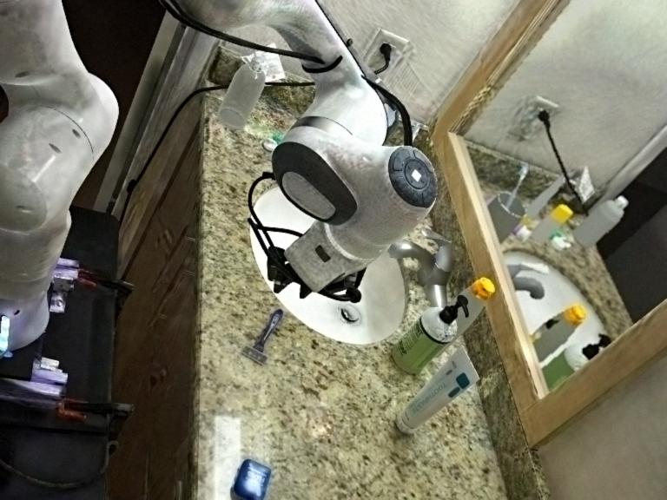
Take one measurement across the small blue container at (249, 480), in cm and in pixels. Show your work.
Actual span ≈ 4.4 cm
Endpoints: (237, 476), (267, 486)
Span in pixels = √((267 - 237)² + (486 - 476)²) = 32 px
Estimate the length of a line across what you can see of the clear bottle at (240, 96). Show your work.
Actual span ≈ 6.3 cm
Endpoints: (227, 90), (255, 104)
Span in pixels = √((255 - 227)² + (104 - 90)²) = 31 px
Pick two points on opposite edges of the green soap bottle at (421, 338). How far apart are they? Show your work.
Actual span ≈ 6.8 cm
Endpoints: (409, 327), (438, 353)
Span in pixels = √((438 - 409)² + (353 - 327)²) = 39 px
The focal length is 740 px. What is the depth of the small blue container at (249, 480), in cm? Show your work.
Distance = focal length · actual span / span in pixels = 740 · 4.4 / 32 = 101.8 cm
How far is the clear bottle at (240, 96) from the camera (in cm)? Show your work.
Distance = focal length · actual span / span in pixels = 740 · 6.3 / 31 = 150.4 cm
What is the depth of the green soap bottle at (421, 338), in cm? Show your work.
Distance = focal length · actual span / span in pixels = 740 · 6.8 / 39 = 129.0 cm
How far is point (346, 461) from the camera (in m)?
1.137
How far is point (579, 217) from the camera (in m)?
1.278
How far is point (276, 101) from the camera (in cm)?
169.4
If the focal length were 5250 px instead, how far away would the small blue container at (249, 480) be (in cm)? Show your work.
Distance = focal length · actual span / span in pixels = 5250 · 4.4 / 32 = 721.9 cm
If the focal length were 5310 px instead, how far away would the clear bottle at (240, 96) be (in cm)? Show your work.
Distance = focal length · actual span / span in pixels = 5310 · 6.3 / 31 = 1079.1 cm
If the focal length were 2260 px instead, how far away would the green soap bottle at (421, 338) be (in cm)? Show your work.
Distance = focal length · actual span / span in pixels = 2260 · 6.8 / 39 = 394.1 cm
